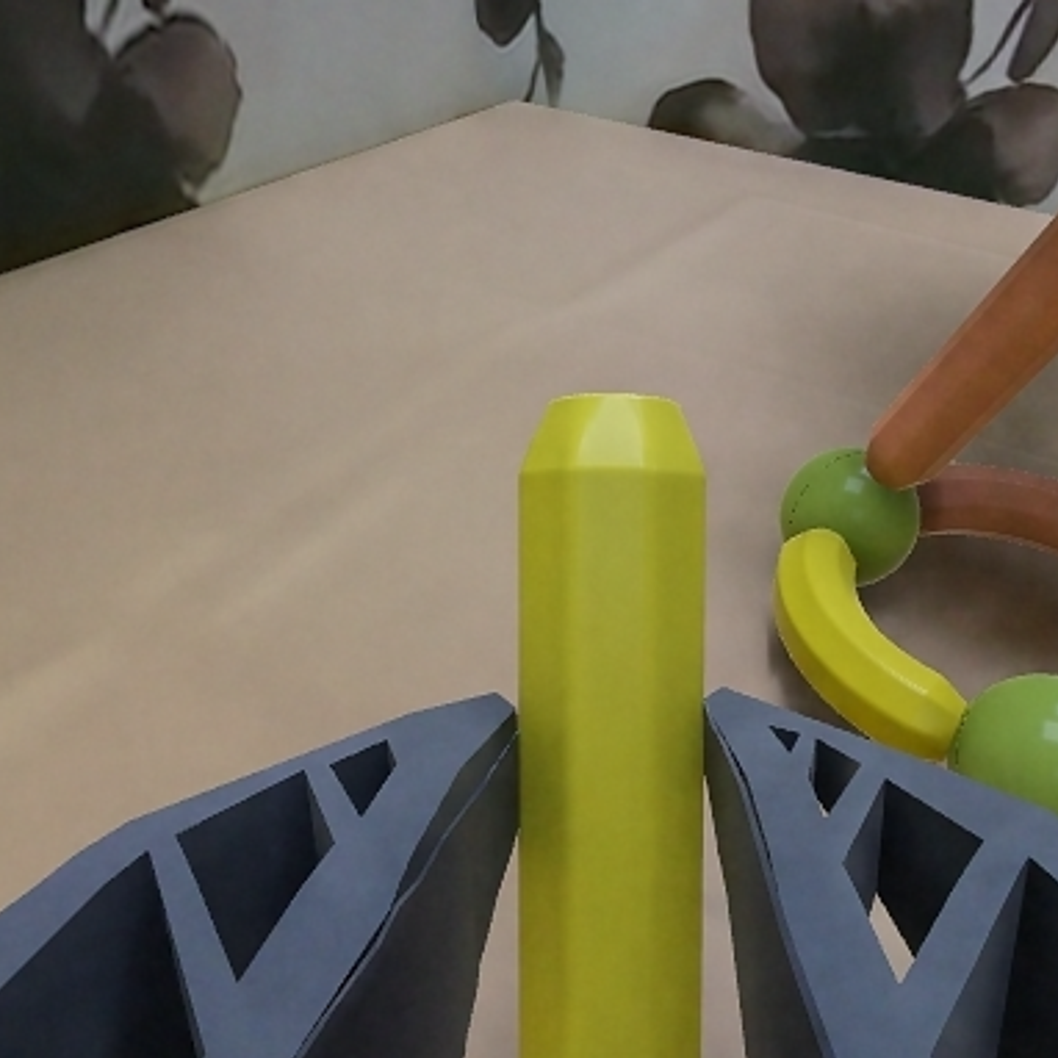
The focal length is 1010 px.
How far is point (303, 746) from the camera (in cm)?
19.2
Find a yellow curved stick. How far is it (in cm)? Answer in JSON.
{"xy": [865, 682], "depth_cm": 19.3}
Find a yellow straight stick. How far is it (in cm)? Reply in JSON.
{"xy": [599, 1051], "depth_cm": 8.9}
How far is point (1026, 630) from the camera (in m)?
0.250
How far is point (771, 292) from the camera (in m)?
0.416
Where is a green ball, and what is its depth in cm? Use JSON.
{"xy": [887, 541], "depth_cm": 23.4}
